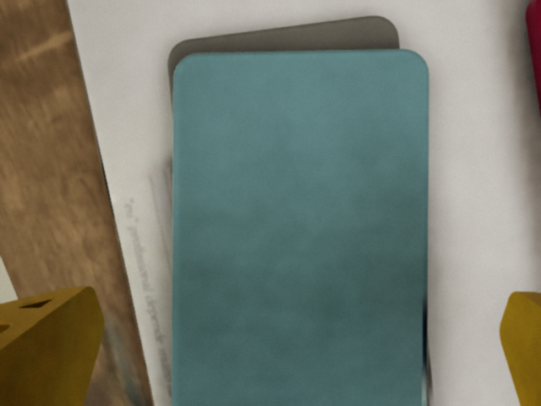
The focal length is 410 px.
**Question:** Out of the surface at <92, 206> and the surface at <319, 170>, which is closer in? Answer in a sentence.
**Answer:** Comparing the surface at <92, 206> with the surface at <319, 170>, the nearer to the camera is the surface at <319, 170>.

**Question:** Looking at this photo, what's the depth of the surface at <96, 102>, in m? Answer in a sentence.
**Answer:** The range from the camera to the surface at <96, 102> is 0.142 m.

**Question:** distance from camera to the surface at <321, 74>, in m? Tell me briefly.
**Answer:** The depth at the surface at <321, 74> is 0.122 m.

